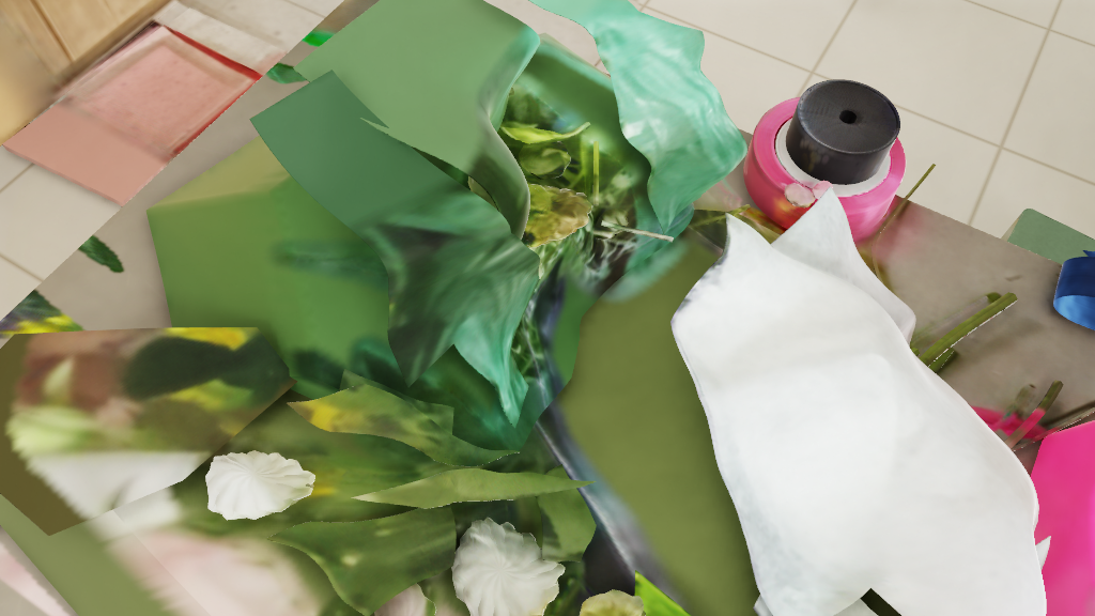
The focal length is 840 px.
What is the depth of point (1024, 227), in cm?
116.3
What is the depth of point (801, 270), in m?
0.317
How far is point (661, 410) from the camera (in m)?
0.344
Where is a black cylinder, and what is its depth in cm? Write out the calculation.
Pixel: (860, 137)
Edge pixels: (817, 179), (865, 84)
Size in the image = √((865 - 817)² + (179 - 84)²) = 106 px
Actual size ≈ 5.6 cm
Depth = focal length × actual size / size in the image = 840 × 5.6 / 106 = 44.4 cm
